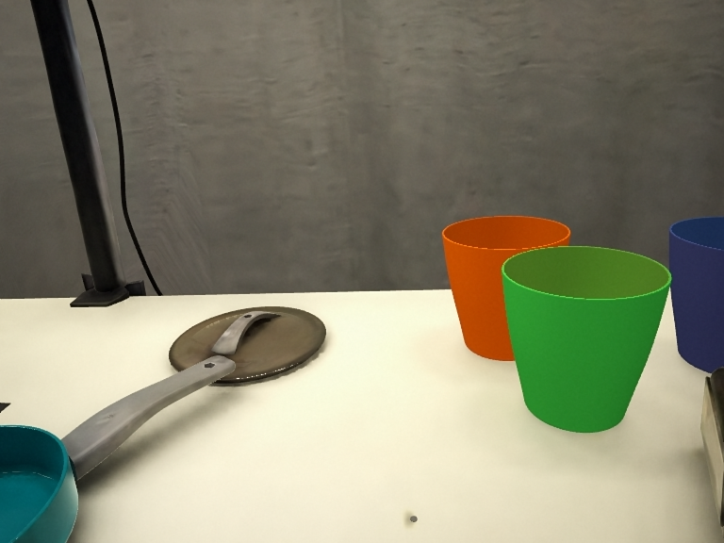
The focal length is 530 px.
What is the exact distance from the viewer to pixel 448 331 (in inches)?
15.16

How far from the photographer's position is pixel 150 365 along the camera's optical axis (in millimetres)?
368

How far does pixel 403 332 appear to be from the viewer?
389 mm

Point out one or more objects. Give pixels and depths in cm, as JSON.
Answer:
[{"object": "green cup", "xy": [598, 361], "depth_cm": 24.1}, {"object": "small teal pan", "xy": [37, 501], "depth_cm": 24.6}]

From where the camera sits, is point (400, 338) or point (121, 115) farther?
point (121, 115)

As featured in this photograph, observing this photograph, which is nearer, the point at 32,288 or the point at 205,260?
the point at 205,260

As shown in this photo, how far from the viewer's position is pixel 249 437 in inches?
11.17

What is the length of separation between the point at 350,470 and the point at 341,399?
6.2cm

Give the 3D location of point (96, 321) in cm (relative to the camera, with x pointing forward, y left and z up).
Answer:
(44.6, 22.5, -4.3)

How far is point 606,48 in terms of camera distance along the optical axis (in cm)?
77.8

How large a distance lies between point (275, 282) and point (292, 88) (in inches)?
13.38

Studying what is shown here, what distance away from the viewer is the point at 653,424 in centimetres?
27.1

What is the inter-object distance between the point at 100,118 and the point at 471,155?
0.627m

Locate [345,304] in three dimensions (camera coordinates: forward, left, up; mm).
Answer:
(443, 14, -28)

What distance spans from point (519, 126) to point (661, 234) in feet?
0.946

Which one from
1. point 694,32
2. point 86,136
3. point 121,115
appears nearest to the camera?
point 86,136

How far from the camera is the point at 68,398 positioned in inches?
13.15

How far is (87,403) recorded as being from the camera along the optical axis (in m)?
0.327
